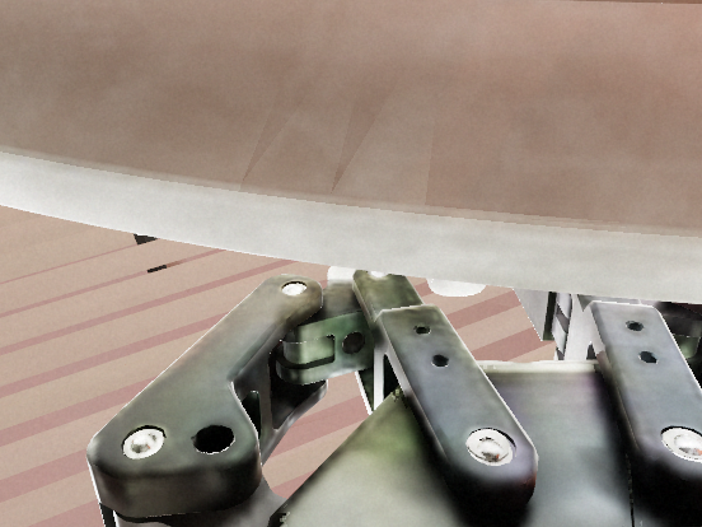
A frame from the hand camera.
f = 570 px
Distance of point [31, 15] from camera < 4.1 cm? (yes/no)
No

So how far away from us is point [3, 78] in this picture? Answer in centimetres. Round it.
8

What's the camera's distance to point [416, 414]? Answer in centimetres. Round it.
9

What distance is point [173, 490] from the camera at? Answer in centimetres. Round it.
8

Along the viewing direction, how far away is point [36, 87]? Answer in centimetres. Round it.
8

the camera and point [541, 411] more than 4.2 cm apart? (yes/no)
Yes

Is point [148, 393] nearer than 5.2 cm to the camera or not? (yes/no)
No

